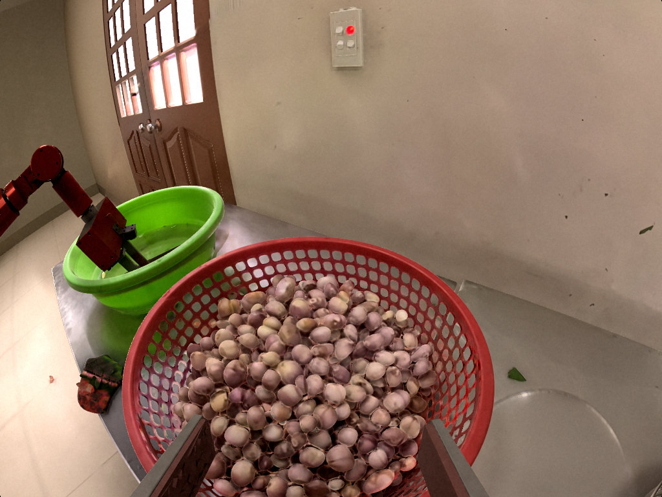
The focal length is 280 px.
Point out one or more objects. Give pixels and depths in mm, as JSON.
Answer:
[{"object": "purple shallot", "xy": [235, 376], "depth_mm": 266}, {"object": "wall switch panel", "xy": [341, 38], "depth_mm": 455}, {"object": "red plastic basket", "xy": [134, 412], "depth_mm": 187}]

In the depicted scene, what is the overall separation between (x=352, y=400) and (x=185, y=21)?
1.140 m

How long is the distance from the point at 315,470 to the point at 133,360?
21.9cm

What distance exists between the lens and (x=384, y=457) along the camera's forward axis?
222 mm

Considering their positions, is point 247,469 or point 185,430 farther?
point 247,469

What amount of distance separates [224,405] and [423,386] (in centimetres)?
22.4

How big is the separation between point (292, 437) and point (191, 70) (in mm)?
1090

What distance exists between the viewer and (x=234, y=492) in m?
0.191

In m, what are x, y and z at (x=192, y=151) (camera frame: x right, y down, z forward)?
(-0.552, -0.385, 0.998)

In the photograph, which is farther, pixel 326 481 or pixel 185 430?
pixel 326 481

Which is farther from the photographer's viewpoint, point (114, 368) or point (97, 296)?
point (97, 296)

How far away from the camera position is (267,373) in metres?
0.268

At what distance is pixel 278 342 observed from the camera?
30.8cm

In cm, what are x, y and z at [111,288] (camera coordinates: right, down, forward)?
(-34.5, 6.3, 35.2)

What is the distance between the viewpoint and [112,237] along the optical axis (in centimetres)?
40.2

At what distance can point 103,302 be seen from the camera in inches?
16.37

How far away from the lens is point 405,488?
200mm

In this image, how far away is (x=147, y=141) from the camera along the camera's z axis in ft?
4.009
